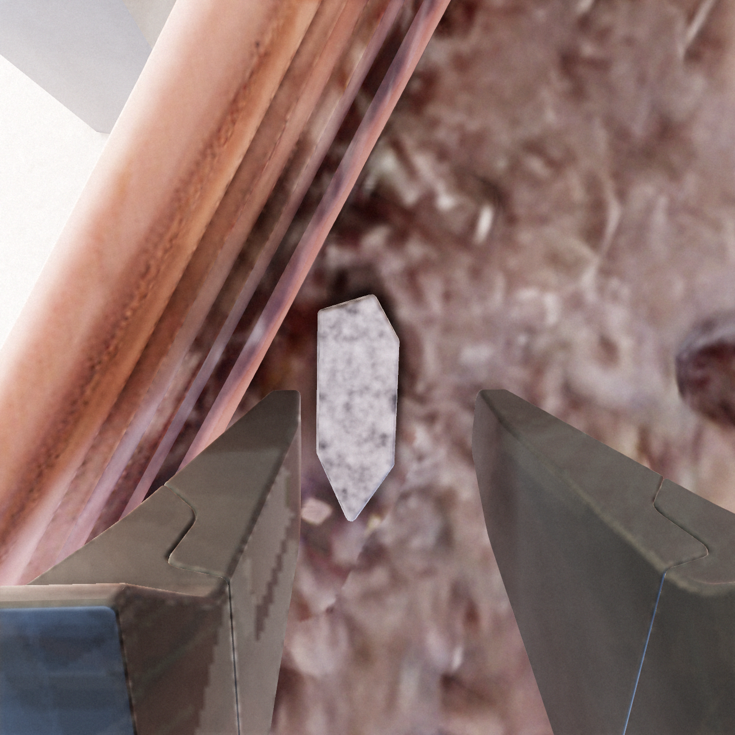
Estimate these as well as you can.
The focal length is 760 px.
**Tell me how far into the scene the spot at (336, 214) sits, measured from the camera.**
approximately 5.7 inches

**camera to the speckled grey shard at (360, 393) longer than camera to the spot at (177, 351)?**
yes

**What is the depth value of the spot at (192, 186)?**
approximately 3.2 inches

**Compared with the spot at (147, 136), is the spot at (439, 219) closer to the camera?**
no

**Give me the depth of the spot at (224, 285).**
approximately 4.2 inches

**Can you estimate how far the spot at (177, 351) is from the speckled grey shard at (360, 393)?**
approximately 1.6 inches

**Tell me the distance from the viewpoint to the spot at (270, 150).**
approximately 3.7 inches

